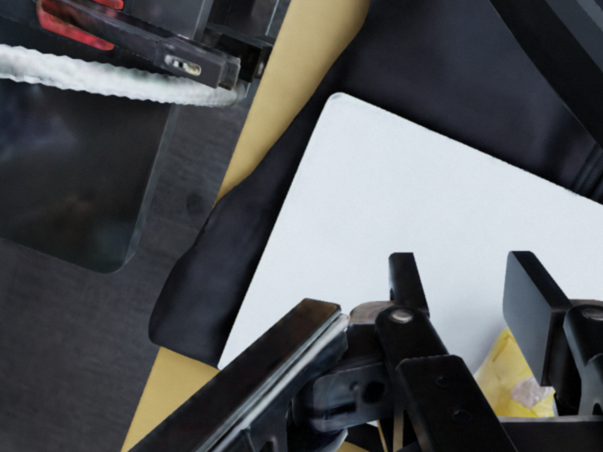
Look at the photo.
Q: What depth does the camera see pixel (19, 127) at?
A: Estimated at 362 millimeters.
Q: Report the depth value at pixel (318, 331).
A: It's 112 millimeters away.
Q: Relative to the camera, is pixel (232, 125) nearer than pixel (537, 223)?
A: no
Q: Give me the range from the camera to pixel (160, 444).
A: Estimated at 84 millimeters.
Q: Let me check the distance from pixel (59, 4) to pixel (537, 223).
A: It comes to 287 millimeters.
